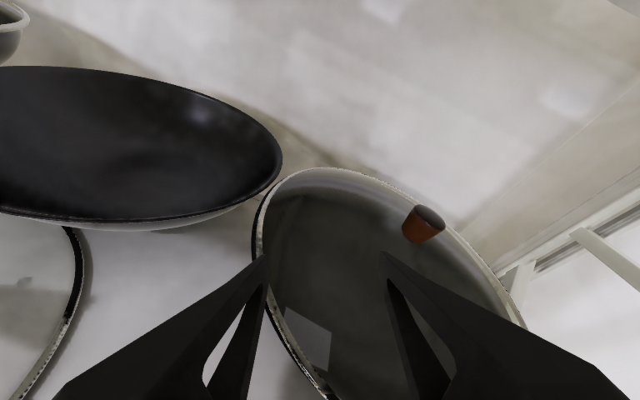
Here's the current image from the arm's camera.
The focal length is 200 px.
- How far does the spot at pixel <11, 175> lie from the point of view of this shot, in centimeters?
- 20.3 cm.
- Quick one: depth of the black wok @ <152, 178>, in centimeters?
- 30.0 cm.
- For this image, determine the depth of the spot at pixel <122, 150>. (Unit: centimeters)
- 31.5 cm.
- how far away is the spot at pixel <143, 152> from the camera in this shot
(Unit: centimeters)
- 33.1 cm.
- Between the spot at pixel <169, 342> and the spot at pixel <291, 336>, what's closest to the camera?
- The spot at pixel <169, 342>.
- Camera-to-spot at pixel <211, 328> range, in centimeters?
- 5.7 cm.
